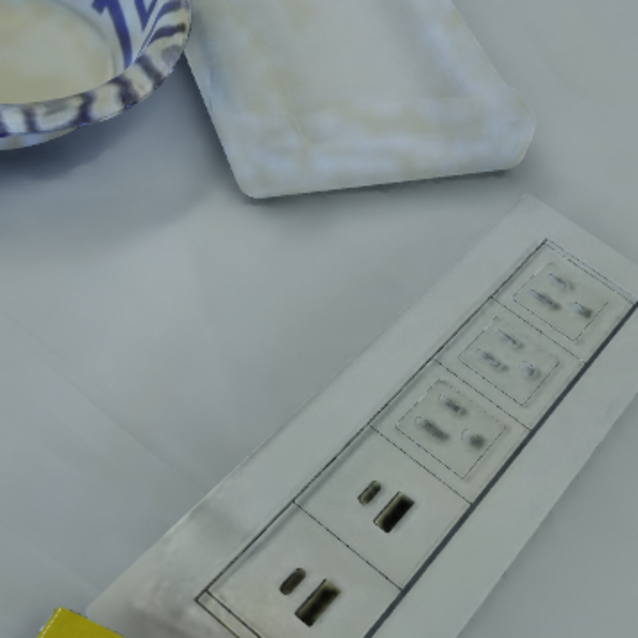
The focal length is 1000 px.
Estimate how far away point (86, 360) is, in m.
0.31
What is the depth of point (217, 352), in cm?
32.4
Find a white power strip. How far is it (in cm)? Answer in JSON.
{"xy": [531, 358], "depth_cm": 34.5}
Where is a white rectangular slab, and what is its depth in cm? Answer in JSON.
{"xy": [363, 24], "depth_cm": 41.5}
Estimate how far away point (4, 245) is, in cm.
33.4
